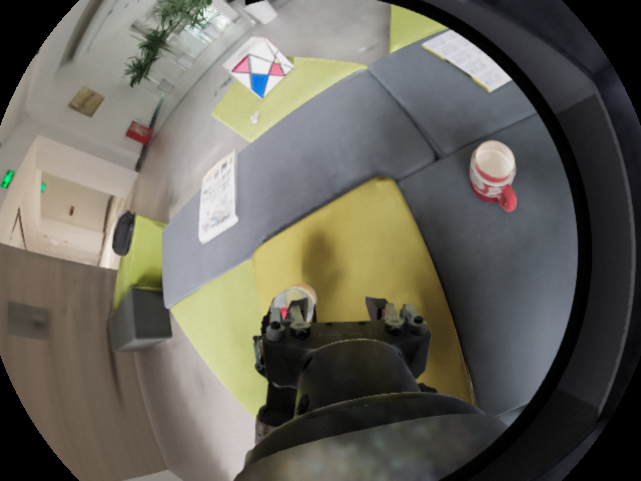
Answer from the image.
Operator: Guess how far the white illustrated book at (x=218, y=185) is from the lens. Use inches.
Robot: 34.7 inches
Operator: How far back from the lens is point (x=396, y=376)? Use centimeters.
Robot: 6.3 centimeters
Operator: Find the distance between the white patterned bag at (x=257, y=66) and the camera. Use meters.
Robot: 0.755 meters
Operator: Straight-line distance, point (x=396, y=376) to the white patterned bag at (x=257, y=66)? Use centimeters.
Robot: 106.2 centimeters
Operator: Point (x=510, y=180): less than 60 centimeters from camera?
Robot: Yes
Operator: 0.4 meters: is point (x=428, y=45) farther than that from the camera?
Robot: Yes
